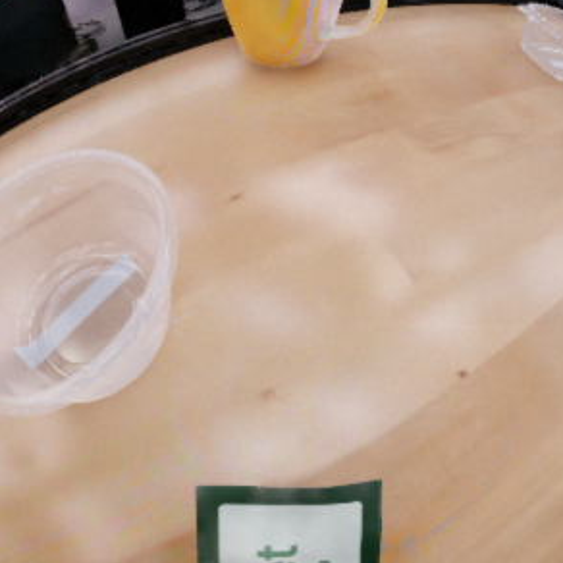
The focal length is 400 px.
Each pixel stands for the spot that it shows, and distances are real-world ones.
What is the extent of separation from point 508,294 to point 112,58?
304 millimetres

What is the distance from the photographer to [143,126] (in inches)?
9.08

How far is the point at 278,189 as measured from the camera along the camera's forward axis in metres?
0.20

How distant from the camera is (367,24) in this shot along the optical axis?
208 millimetres

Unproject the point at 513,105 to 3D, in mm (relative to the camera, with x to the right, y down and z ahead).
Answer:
(181, -142, 252)

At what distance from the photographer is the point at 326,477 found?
0.14 meters

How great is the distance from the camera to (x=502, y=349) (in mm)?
161

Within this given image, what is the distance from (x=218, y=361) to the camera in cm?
15.9

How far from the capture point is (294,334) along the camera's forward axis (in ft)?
0.54

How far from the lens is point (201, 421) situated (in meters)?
0.15

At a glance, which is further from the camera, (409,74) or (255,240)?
(409,74)

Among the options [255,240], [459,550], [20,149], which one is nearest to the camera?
[459,550]

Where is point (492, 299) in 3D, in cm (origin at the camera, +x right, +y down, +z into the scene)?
(10.2, 0.7, 17.3)

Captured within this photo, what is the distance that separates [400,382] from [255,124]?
169 mm

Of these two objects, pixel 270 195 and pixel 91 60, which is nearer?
pixel 270 195

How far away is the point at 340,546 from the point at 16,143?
0.31 meters

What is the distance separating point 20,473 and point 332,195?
20.2 centimetres
